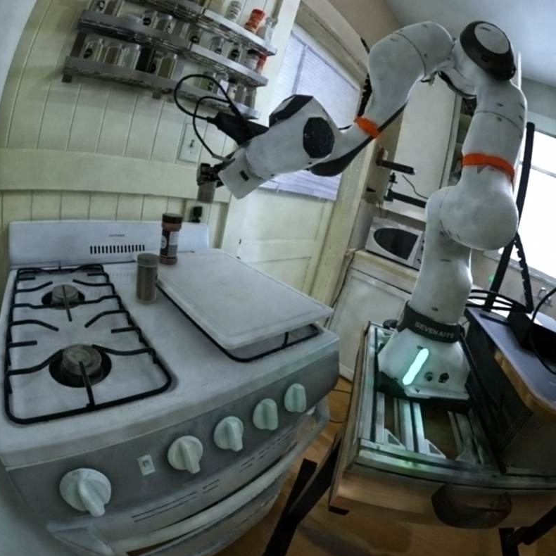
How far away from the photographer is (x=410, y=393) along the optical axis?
433 mm

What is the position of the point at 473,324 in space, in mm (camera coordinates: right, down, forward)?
(446, 108, 521)

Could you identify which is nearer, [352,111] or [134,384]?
[134,384]

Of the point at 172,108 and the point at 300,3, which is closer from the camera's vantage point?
the point at 172,108

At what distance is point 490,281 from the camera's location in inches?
62.96

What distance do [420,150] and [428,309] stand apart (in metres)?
1.55

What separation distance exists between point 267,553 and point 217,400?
0.78 metres

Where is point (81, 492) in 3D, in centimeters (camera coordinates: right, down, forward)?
(-19.5, 21.7, 16.8)

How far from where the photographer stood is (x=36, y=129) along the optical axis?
0.41 meters

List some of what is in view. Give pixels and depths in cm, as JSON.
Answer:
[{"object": "burner grate", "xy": [78, 411], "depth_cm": 22.7}, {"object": "white stove cover board", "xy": [202, 288], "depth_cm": 54.2}, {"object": "grey spice shaker", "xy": [150, 288], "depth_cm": 49.9}]

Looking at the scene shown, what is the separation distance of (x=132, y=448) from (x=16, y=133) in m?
0.71

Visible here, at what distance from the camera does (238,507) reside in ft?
1.71

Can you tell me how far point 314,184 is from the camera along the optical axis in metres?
1.45

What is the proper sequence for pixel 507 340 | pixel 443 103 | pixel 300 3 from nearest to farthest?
pixel 507 340 → pixel 300 3 → pixel 443 103

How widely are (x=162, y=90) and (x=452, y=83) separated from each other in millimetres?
725

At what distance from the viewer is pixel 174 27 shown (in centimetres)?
52.4

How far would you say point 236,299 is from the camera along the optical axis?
530 millimetres

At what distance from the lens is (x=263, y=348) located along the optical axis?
0.51 metres
